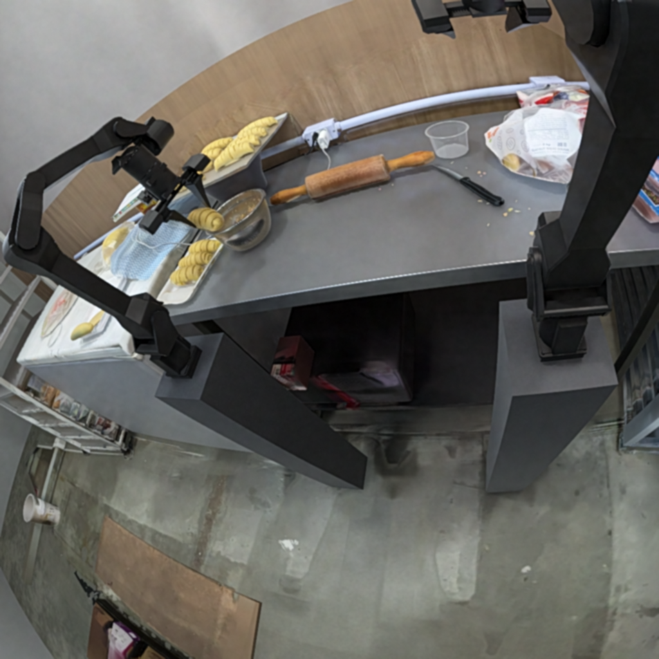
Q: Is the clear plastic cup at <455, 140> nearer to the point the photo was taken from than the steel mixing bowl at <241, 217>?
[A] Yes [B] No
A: A
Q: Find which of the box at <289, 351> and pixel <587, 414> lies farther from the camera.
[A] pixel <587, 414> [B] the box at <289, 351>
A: B
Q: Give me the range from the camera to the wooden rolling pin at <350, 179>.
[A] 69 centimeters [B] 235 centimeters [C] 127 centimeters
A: A
